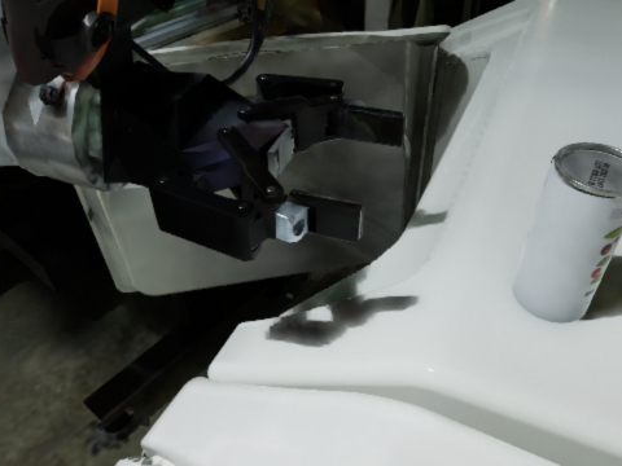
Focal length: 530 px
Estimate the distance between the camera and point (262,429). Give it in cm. 27.6 cm
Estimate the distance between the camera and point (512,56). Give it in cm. 60.3 cm
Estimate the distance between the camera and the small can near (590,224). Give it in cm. 23.8 cm
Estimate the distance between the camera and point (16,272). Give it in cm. 163.3 cm
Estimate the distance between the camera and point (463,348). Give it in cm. 26.9 cm
